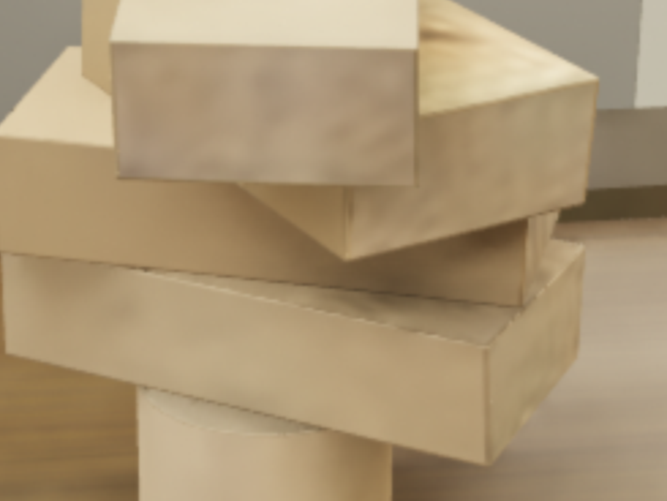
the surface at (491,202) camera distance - 29.3 cm
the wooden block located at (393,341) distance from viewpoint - 30.8 cm
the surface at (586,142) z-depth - 29.7 cm
